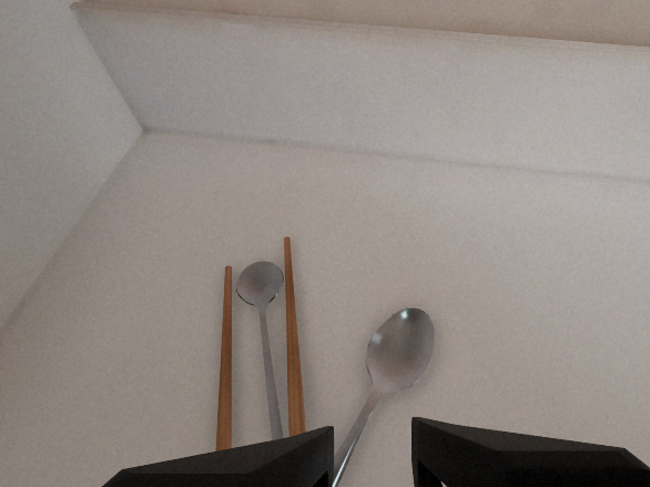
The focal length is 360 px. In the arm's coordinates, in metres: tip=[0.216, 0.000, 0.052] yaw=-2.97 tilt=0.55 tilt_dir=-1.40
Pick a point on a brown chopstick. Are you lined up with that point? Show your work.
Brown chopstick: at (295, 425)
Spot straight below the gripper: (372, 457)
Offset right in the picture: about -0.041 m
Offset up in the picture: about 0.014 m
Picture right, in the arm's axes = (cos(yaw), sin(yaw)) = (cos(-2.97), sin(-2.97)) = (-0.985, -0.171)
Picture up, in the arm's axes = (-sin(yaw), cos(yaw)) = (0.171, -0.985)
Move = offset right * picture right + offset up * picture up = -0.041 * (-0.985, -0.171) + 0.014 * (0.171, -0.985) = (0.043, -0.007) m
New position = tip + move = (0.216, 0.000) + (0.043, -0.007) = (0.259, -0.007) m
Length of the move = sqrt(0.043^2 + (-0.007)^2) = 0.044 m
Lined up (within 0.02 m)? 0.044 >= 0.02, so no
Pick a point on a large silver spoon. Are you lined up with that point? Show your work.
Large silver spoon: at (388, 369)
Spot straight below the gripper: (372, 457)
Offset right in the picture: about 0.009 m
Offset up in the picture: about 0.046 m
Picture right, in the arm's axes = (cos(yaw), sin(yaw)) = (cos(-2.97), sin(-2.97)) = (-0.985, -0.171)
Picture up, in the arm's axes = (-sin(yaw), cos(yaw)) = (0.171, -0.985)
Move = offset right * picture right + offset up * picture up = 0.009 * (-0.985, -0.171) + 0.046 * (0.171, -0.985) = (-0.001, -0.047) m
New position = tip + move = (0.216, 0.000) + (-0.001, -0.047) = (0.215, -0.047) m
Length of the move = sqrt((-0.001)^2 + (-0.047)^2) = 0.047 m
Lined up (within 0.02 m)? 0.047 >= 0.02, so no
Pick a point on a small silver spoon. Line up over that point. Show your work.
Small silver spoon: at (261, 291)
Spot straight below the gripper: (372, 457)
Offset right in the picture: about -0.077 m
Offset up in the picture: about 0.099 m
Picture right, in the arm's axes = (cos(yaw), sin(yaw)) = (cos(-2.97), sin(-2.97)) = (-0.985, -0.171)
Picture up, in the arm's axes = (-sin(yaw), cos(yaw)) = (0.171, -0.985)
Move = offset right * picture right + offset up * picture up = -0.077 * (-0.985, -0.171) + 0.099 * (0.171, -0.985) = (0.093, -0.084) m
New position = tip + move = (0.216, 0.000) + (0.093, -0.084) = (0.309, -0.084) m
Length of the move = sqrt(0.093^2 + (-0.084)^2) = 0.125 m
Already lined up (within 0.02 m)? 0.125 >= 0.02, so no
